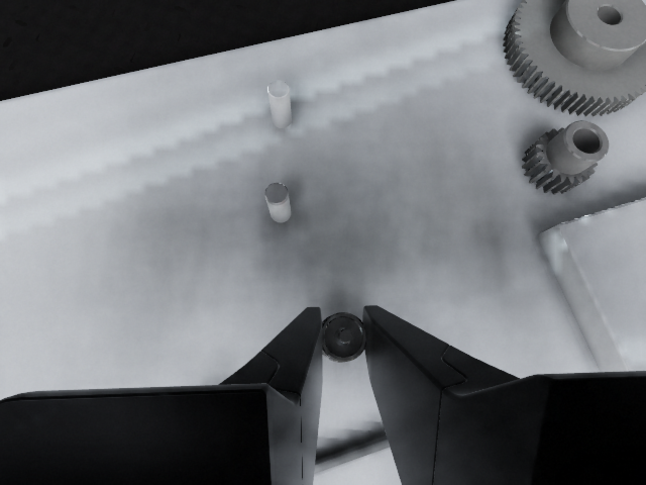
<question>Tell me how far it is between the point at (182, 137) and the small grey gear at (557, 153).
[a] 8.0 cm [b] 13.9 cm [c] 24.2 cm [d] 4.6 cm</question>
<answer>[b] 13.9 cm</answer>
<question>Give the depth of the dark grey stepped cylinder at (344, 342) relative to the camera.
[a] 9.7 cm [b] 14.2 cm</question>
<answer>[a] 9.7 cm</answer>
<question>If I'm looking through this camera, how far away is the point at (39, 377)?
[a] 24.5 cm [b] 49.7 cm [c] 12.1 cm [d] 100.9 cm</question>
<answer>[c] 12.1 cm</answer>
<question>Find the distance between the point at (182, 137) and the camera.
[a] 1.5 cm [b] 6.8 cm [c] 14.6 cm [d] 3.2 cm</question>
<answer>[c] 14.6 cm</answer>
